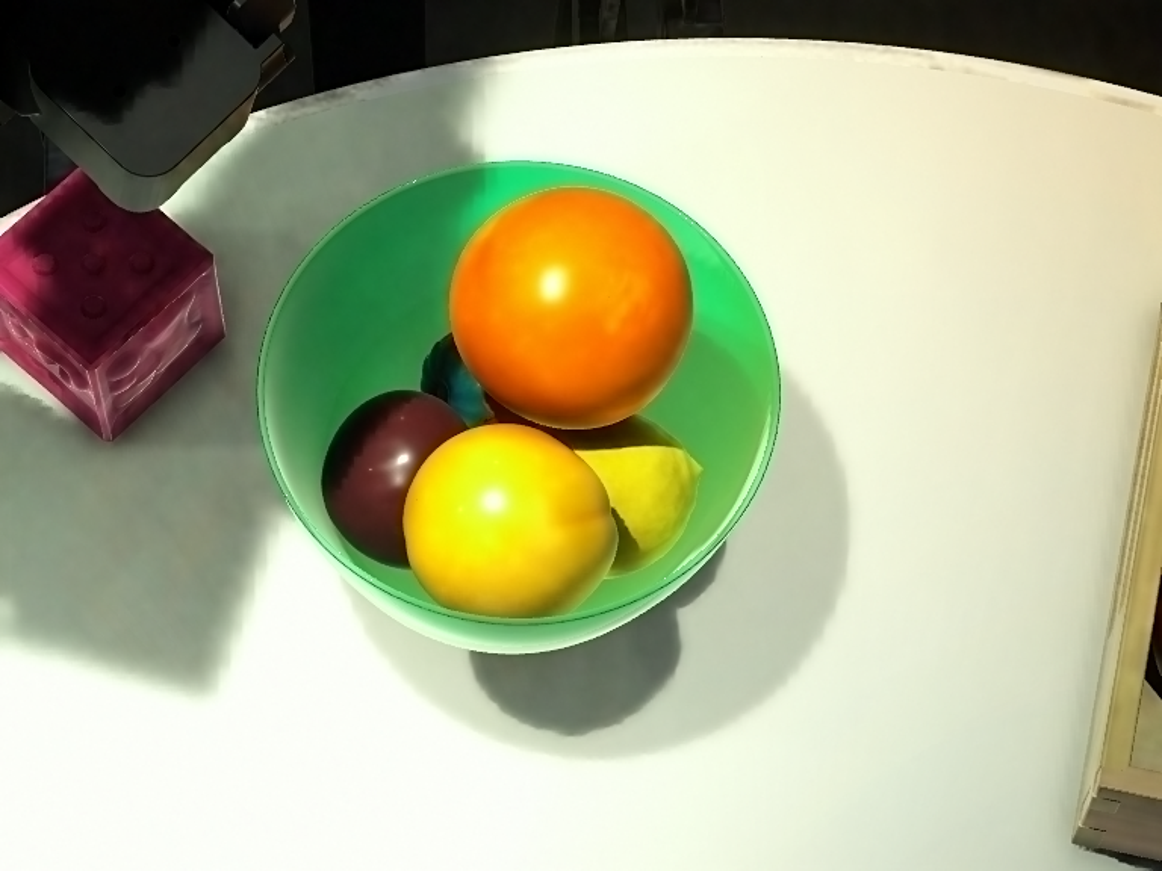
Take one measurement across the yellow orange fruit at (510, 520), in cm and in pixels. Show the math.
True size ≈ 6.1 cm
Endpoints: (402, 520), (613, 520)
Apparent size = 613 - 402 = 211 px
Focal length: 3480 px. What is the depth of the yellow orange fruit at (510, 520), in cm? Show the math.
Distance = focal length × true size / apparent size = 3480 × 6.1 / 211 = 100.6 cm
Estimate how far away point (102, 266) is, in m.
1.058
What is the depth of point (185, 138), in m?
0.889
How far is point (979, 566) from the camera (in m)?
1.079
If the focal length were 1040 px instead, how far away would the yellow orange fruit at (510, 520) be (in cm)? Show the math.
Distance = focal length × true size / apparent size = 1040 × 6.1 / 211 = 30.1 cm
